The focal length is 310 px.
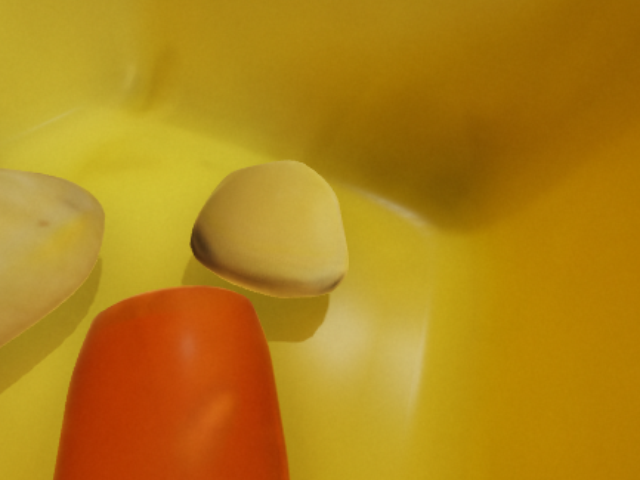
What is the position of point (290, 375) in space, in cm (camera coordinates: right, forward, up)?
(-0.8, 7.5, -3.0)

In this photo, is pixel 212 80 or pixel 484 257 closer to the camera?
pixel 484 257

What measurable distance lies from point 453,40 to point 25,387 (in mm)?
141

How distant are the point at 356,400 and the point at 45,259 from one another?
2.88 inches

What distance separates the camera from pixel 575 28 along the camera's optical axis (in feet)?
0.27

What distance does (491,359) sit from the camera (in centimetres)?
7.7

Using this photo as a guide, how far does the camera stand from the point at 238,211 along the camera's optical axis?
6.8cm

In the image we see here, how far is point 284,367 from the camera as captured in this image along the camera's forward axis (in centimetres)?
7.5

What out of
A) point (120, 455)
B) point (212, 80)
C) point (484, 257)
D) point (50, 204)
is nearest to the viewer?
point (120, 455)

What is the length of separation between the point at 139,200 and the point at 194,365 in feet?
0.25

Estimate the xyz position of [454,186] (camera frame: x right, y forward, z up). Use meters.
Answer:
(0.043, 0.109, 0.019)

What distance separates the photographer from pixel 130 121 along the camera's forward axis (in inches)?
4.62

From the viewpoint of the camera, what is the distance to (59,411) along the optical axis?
0.200 feet

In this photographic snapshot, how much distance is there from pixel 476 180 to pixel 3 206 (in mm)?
123

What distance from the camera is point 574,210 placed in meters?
0.08

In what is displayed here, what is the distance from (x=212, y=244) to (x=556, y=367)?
0.227ft

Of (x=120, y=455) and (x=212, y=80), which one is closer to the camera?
(x=120, y=455)

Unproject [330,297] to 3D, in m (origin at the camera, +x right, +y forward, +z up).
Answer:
(0.001, 0.088, -0.015)

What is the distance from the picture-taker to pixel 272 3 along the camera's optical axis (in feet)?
0.32

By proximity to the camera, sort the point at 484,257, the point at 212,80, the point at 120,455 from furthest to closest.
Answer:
the point at 212,80
the point at 484,257
the point at 120,455

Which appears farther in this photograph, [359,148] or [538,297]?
[359,148]

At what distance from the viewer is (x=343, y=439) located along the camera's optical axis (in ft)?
0.23

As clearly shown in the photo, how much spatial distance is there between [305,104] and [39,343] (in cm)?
10.8
